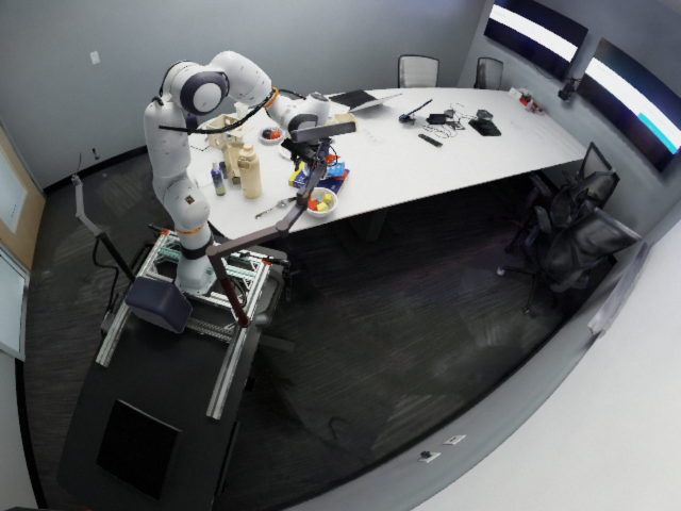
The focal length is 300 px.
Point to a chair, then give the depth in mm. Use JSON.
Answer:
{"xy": [428, 68], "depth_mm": 2250}

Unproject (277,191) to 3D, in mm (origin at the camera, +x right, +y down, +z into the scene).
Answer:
(-293, -298, 1340)

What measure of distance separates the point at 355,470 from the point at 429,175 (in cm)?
167.3

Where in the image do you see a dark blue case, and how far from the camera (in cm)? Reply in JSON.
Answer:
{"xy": [164, 306], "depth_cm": 77.2}

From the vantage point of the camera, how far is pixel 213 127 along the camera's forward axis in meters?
1.370

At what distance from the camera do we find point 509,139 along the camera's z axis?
199.9 cm

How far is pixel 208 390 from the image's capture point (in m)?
0.814

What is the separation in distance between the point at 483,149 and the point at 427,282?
3.395 ft

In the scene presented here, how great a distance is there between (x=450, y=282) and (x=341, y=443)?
134.8 cm

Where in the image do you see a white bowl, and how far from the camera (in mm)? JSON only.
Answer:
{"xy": [315, 194], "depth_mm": 1303}

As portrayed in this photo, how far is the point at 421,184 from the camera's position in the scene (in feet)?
4.889

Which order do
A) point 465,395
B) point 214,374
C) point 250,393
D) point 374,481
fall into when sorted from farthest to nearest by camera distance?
1. point 465,395
2. point 250,393
3. point 374,481
4. point 214,374

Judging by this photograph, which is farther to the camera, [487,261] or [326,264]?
[487,261]

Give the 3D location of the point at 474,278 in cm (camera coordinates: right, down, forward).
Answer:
(103.3, 17.7, 214.7)

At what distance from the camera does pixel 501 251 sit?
2.343m

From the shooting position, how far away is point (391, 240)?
7.322ft

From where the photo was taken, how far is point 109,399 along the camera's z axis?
71.3cm

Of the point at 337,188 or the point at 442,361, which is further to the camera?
the point at 442,361

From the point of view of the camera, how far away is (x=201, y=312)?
960 mm

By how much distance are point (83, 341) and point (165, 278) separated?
133.6 cm
